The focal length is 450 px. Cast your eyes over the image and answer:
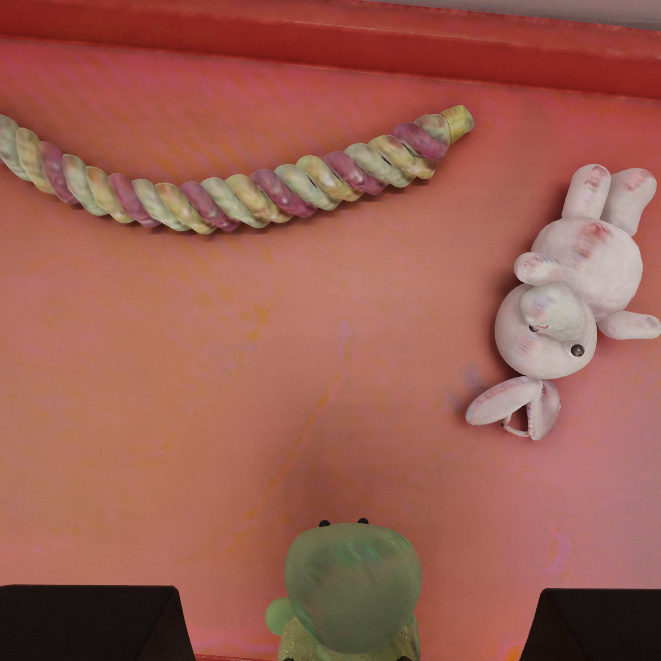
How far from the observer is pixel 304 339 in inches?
7.64

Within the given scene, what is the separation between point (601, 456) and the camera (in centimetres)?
19.2

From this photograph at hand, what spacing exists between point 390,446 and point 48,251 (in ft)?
0.557

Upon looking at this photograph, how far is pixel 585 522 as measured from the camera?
0.193 meters

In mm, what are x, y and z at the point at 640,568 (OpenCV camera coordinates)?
(140, 107, 193)

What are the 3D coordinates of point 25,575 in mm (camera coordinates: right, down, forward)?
(-136, 110, 203)

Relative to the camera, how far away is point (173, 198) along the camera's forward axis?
180 mm

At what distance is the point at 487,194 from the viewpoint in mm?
189

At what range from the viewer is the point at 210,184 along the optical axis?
0.181m

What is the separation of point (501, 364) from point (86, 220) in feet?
0.620

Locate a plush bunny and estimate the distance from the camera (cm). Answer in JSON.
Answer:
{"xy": [581, 260], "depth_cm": 15.4}

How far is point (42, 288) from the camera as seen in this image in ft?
0.646

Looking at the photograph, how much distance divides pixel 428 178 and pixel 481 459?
123 millimetres

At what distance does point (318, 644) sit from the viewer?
4.72 inches

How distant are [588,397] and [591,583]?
85mm
